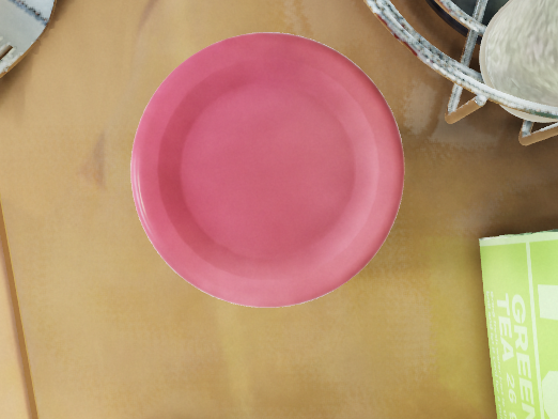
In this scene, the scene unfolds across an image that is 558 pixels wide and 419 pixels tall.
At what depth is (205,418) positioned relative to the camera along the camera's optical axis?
26.5 cm

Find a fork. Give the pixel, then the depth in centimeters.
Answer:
(14, 2), 26.6 centimeters

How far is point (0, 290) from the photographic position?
0.263 m

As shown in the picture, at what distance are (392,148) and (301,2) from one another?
146 millimetres

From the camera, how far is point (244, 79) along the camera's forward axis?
14.3 centimetres

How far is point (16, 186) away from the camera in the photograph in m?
0.265

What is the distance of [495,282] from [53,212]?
0.156 m

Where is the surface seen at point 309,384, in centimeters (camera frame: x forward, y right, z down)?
(26.8, 1.1, 6.3)

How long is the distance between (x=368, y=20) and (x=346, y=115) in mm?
142

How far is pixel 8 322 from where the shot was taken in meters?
0.262

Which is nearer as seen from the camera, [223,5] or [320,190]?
[320,190]

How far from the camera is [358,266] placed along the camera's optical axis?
0.141 m

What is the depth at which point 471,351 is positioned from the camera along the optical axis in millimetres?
272

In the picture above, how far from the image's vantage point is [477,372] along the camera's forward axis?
272mm

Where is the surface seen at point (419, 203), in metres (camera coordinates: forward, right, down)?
(0.274, 0.050, -0.002)

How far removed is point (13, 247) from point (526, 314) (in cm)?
17.5
